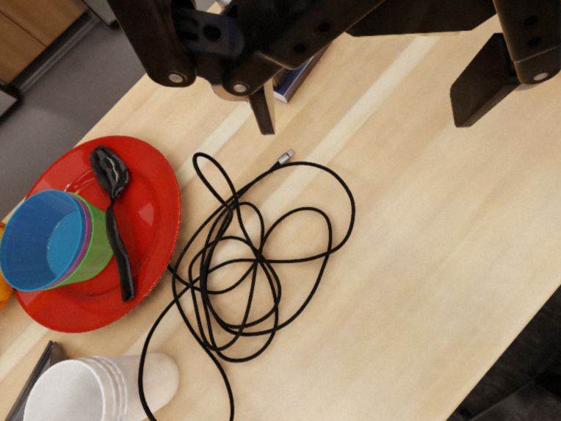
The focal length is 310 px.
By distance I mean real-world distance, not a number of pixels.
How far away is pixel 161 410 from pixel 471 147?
450 mm

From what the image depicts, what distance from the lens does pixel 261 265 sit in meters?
0.355

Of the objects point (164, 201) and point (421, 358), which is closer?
point (421, 358)

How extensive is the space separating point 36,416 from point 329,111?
41.7cm

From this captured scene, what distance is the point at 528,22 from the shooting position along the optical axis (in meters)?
0.069

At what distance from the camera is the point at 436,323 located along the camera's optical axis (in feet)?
0.973

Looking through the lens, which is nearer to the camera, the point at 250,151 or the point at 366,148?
the point at 366,148

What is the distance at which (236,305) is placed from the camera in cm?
36.7

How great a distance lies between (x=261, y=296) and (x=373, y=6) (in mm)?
329

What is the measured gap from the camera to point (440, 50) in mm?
370

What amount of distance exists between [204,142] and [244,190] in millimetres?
107

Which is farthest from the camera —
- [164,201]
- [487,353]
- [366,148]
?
[164,201]

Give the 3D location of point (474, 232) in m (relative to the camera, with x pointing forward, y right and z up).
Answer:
(0.306, 0.201, -0.023)

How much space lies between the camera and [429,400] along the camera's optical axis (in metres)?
0.283

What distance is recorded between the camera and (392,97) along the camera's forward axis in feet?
1.227

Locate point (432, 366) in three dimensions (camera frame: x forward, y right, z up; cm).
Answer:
(28.8, 14.7, -15.0)

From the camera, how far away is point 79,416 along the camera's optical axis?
0.314 m
